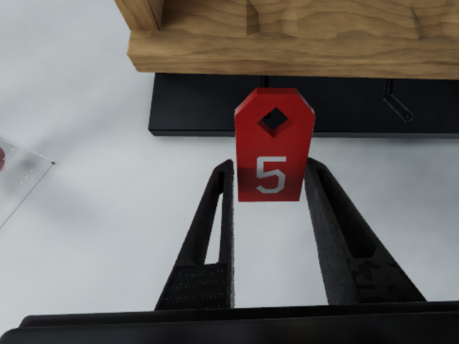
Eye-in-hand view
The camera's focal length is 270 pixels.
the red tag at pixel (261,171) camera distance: 11.6 centimetres
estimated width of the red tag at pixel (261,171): 3.0 centimetres
